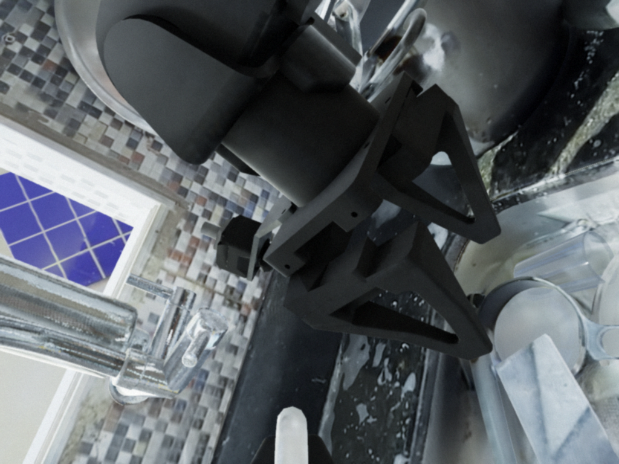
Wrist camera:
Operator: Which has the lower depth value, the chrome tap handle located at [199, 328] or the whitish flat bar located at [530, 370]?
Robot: The chrome tap handle
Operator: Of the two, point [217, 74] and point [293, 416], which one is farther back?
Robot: Point [217, 74]
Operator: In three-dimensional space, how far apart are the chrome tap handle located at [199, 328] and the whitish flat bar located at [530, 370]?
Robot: 29.8 centimetres
